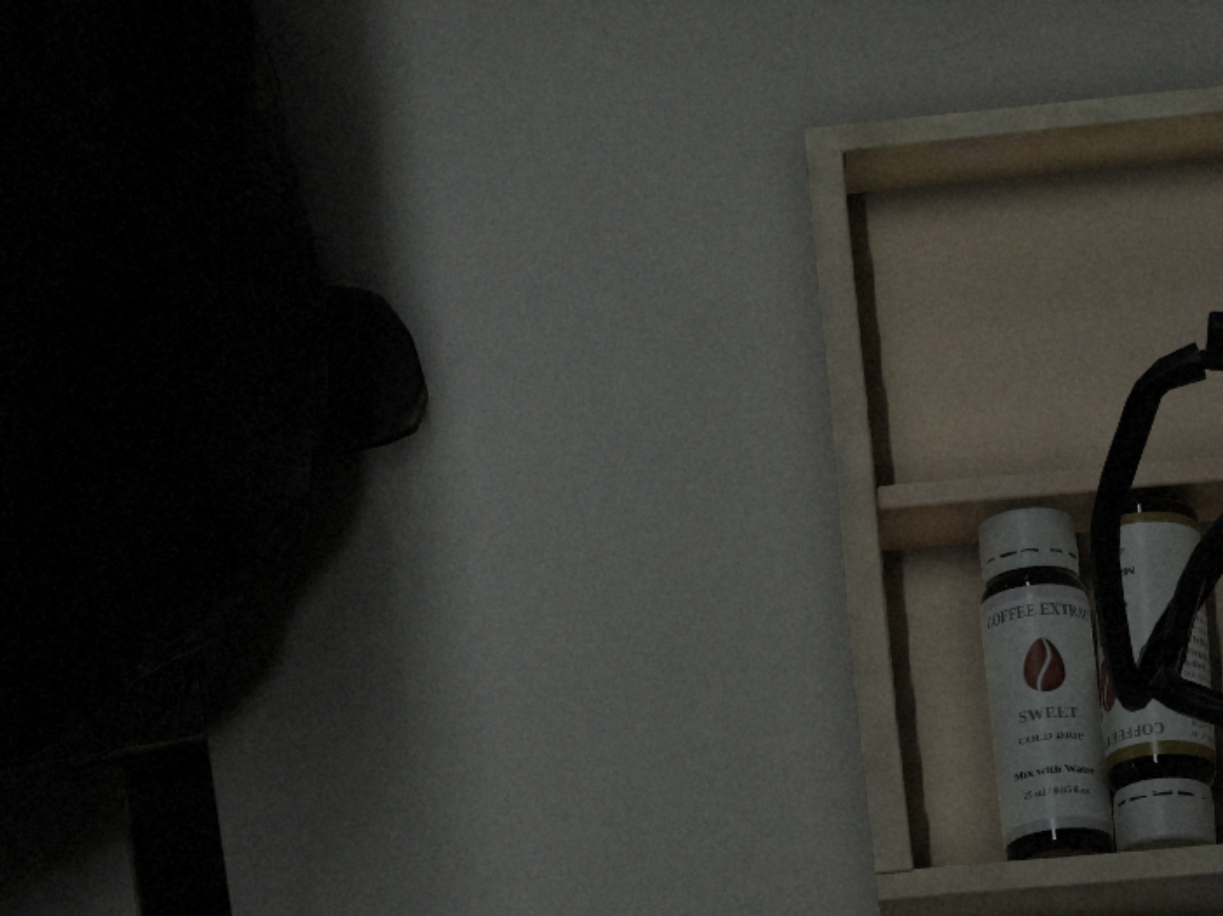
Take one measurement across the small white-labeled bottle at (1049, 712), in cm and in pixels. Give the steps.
Real size: about 2.4 cm
Opposite edges: (991, 718), (1100, 707)
Size in the image = sqrt((1100 - 991)^2 + (718 - 707)^2) = 110 px
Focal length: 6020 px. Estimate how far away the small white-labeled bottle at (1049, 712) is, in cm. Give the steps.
Depth = focal length * real size / size in the image = 6020 * 2.4 / 110 = 131.3 cm
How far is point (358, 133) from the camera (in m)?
1.363
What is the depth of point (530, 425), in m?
1.337
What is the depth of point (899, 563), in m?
1.322
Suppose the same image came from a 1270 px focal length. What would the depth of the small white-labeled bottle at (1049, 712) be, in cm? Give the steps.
Depth = focal length * real size / size in the image = 1270 * 2.4 / 110 = 27.7 cm
